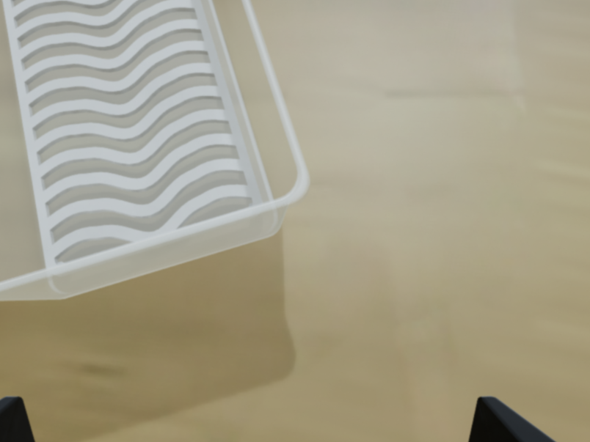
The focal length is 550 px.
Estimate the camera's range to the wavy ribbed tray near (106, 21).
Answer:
0.229 m
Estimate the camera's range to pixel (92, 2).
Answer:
0.232 m
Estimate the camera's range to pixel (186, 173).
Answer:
0.205 m
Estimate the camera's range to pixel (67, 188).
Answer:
0.206 m
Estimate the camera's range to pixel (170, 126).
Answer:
0.212 m
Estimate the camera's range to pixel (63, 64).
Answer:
0.223 m
